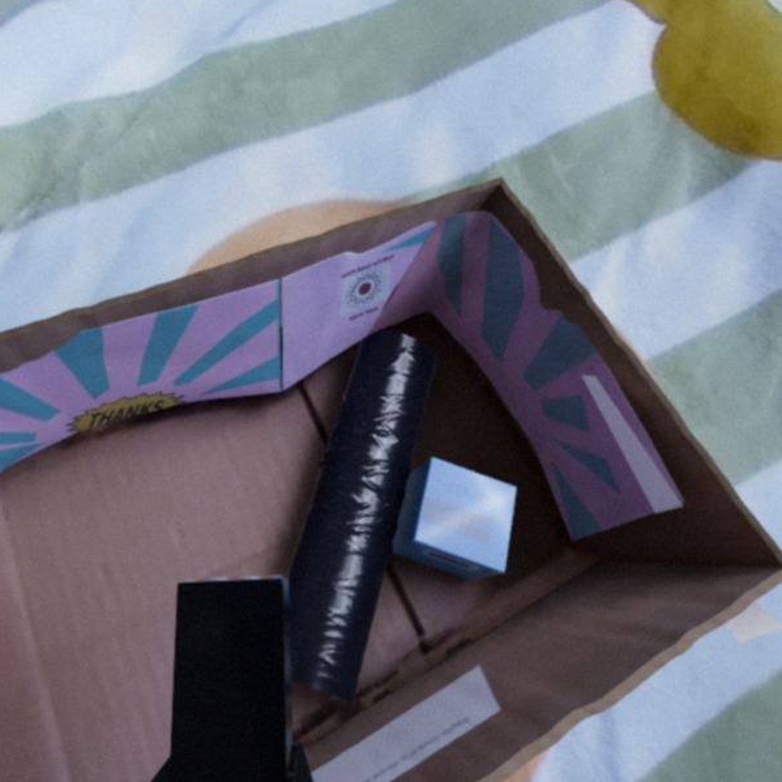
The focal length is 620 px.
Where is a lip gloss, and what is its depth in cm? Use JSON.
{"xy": [226, 735], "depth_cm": 11.0}
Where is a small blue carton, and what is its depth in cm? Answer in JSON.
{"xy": [439, 508], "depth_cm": 24.8}
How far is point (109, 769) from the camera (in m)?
0.223
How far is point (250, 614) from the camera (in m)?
0.117
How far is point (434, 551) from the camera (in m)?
0.245
